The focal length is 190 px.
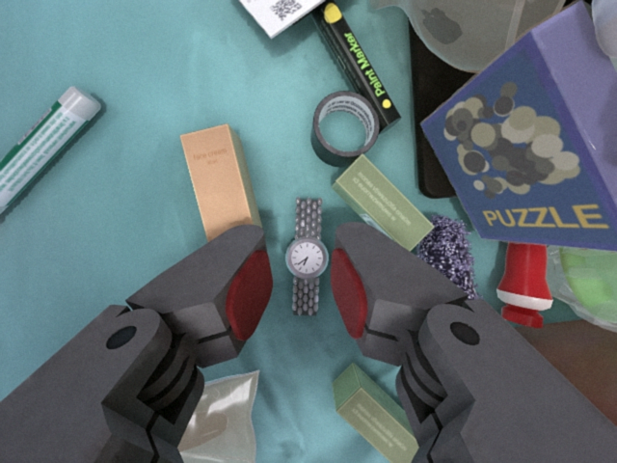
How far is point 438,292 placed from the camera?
58 millimetres

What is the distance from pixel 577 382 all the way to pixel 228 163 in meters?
0.199

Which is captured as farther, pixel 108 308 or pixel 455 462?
pixel 108 308

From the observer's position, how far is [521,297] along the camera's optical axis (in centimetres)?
11.2

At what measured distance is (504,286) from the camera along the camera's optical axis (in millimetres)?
120

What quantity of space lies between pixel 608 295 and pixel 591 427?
125 millimetres

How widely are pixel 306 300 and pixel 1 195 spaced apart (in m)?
0.194

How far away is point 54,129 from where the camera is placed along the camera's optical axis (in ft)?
0.369

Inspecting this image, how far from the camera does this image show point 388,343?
2.61 inches

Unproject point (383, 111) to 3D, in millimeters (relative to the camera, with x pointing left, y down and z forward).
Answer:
(-43, -69, 111)

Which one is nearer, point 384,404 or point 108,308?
point 108,308

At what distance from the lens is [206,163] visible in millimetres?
107

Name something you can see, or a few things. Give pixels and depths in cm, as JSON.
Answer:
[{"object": "green carton", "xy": [407, 221], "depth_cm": 10.7}, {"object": "dark ring", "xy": [339, 99], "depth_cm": 11.4}, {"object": "silver wristwatch", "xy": [308, 247], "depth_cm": 12.0}, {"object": "red tube", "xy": [523, 273], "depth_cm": 11.4}, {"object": "green white marker", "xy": [27, 166], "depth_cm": 11.5}, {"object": "light orange carton", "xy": [219, 176], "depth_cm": 10.7}]

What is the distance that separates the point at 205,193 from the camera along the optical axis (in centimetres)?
10.8

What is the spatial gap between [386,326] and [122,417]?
6.8 centimetres

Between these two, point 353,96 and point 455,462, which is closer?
point 455,462

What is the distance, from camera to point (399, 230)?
10.8cm

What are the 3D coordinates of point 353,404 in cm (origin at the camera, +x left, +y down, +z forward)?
(-2.6, 10.1, 11.3)
